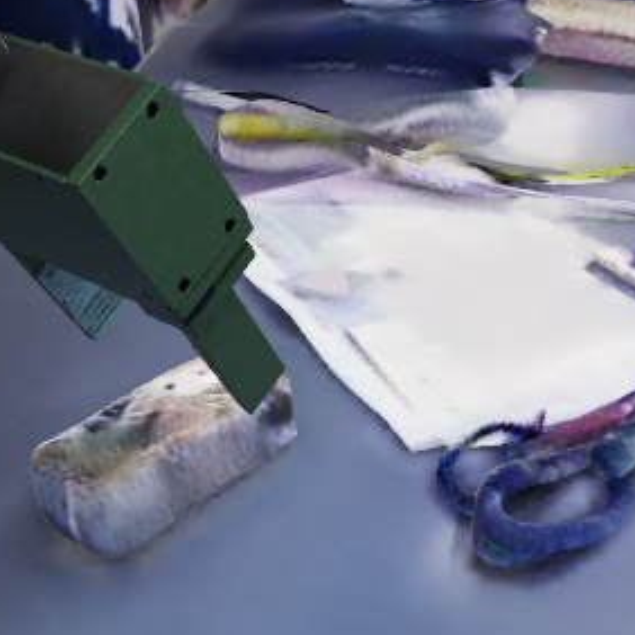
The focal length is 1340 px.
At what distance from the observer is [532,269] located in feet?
2.53

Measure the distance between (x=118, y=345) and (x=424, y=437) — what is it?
185 millimetres

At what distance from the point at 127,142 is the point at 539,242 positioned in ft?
1.46

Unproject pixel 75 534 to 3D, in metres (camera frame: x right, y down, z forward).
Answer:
(-0.102, 0.092, 0.567)

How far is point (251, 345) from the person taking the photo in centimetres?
51.3

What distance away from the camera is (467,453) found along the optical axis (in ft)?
2.07

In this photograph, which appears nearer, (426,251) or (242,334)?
(242,334)

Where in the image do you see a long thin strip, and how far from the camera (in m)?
[377, 129], 0.938 m

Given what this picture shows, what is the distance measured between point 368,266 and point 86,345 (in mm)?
169

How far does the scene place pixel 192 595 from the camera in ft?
1.81

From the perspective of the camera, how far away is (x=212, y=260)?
17.40 inches

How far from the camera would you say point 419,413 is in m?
0.65

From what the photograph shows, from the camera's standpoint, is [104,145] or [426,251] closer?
[104,145]

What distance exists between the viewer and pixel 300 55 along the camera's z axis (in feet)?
3.41

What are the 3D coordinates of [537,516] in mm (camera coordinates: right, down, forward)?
(98, 89, 590)

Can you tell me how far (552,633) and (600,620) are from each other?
2.1cm

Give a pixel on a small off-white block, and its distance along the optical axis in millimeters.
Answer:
(140, 485), 559 millimeters

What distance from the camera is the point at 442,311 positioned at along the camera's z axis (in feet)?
2.40

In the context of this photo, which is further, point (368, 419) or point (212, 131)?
point (212, 131)
